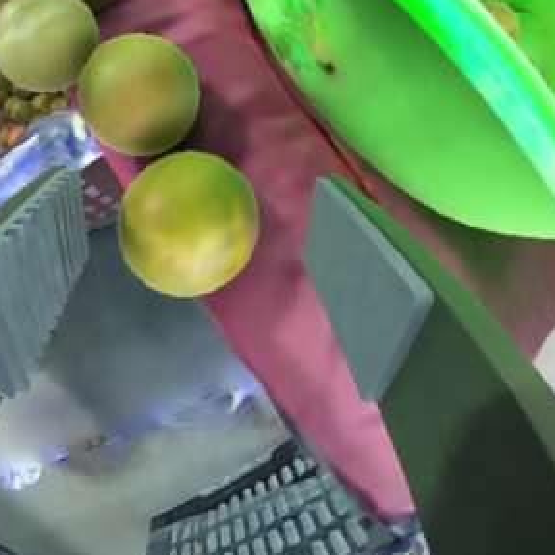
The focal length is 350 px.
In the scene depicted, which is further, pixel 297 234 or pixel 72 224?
pixel 297 234

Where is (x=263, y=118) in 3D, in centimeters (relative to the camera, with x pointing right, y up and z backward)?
(-0.3, 5.0, -10.3)

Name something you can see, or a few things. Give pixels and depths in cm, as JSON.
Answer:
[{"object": "round yellow-green fruit", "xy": [191, 224], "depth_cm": 7.3}]

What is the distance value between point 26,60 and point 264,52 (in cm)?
8.7

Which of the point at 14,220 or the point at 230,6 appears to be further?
the point at 230,6

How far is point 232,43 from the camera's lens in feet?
0.341

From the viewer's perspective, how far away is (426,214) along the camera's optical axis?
0.444ft

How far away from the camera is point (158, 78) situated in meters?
0.071

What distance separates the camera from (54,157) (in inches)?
6.21

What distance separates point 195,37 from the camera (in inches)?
3.90

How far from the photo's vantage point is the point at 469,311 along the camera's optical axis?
0.041 metres

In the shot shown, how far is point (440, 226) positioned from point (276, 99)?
85 mm

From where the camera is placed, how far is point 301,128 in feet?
0.352

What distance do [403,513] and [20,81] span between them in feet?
0.783

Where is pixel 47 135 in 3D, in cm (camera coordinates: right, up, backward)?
(-12.5, 7.7, -15.2)

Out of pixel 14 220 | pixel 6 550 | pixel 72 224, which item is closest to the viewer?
pixel 14 220

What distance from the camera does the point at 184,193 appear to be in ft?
0.238

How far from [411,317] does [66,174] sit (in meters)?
0.071
